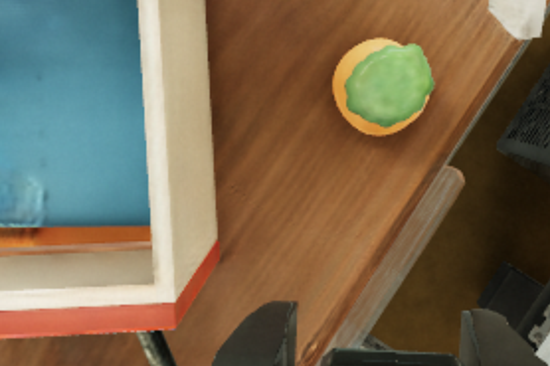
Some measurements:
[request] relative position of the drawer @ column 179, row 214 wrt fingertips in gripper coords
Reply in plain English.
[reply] Should be 60 mm to the left, 36 mm up and 15 mm forward.
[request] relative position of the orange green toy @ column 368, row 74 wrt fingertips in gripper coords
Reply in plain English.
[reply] Should be 1 mm to the left, 73 mm up and 55 mm forward.
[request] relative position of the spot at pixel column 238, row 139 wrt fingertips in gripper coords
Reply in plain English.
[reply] Should be 54 mm to the left, 41 mm up and 90 mm forward.
